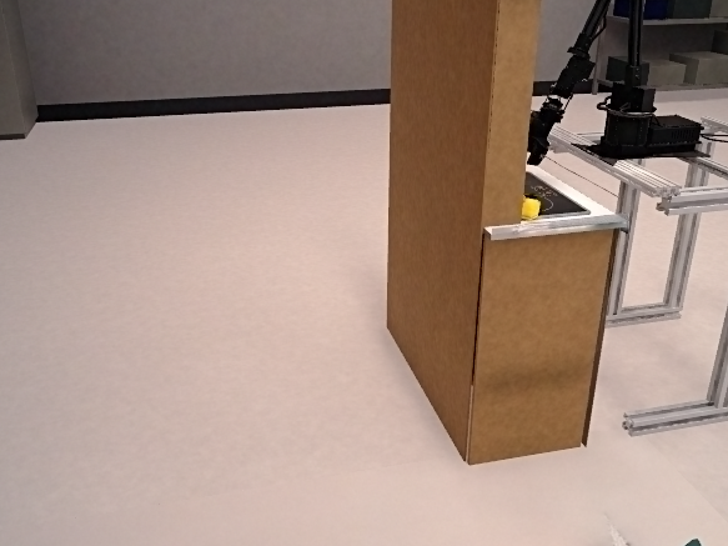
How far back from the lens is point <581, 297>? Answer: ~4.7 feet
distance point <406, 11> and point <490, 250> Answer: ~2.0 feet
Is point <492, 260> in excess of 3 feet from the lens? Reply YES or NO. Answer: YES
